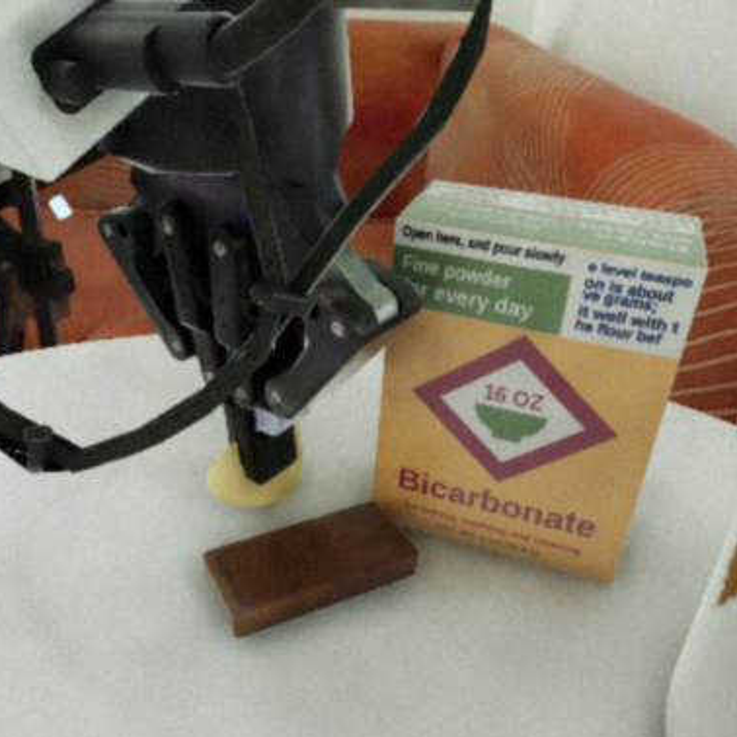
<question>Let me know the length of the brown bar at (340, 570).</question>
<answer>2.7 in</answer>
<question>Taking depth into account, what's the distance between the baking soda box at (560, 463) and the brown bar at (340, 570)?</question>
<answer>3.2 in</answer>
